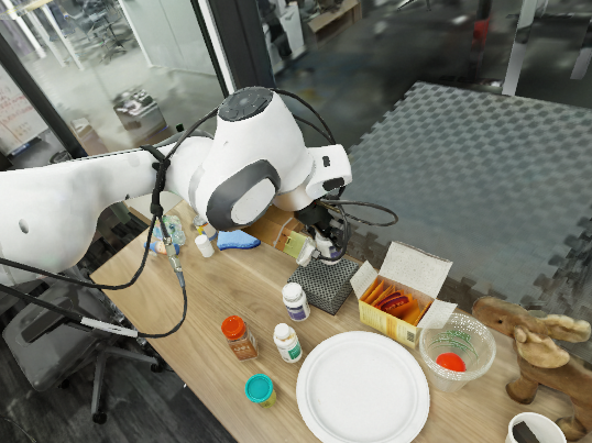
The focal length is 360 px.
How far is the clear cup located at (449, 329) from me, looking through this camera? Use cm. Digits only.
57.3
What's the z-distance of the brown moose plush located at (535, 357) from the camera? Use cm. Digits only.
47.9
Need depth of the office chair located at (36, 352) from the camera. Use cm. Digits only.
145.9
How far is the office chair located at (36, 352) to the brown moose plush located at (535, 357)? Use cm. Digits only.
185.7
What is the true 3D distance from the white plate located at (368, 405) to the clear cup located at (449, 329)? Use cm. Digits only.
18.6
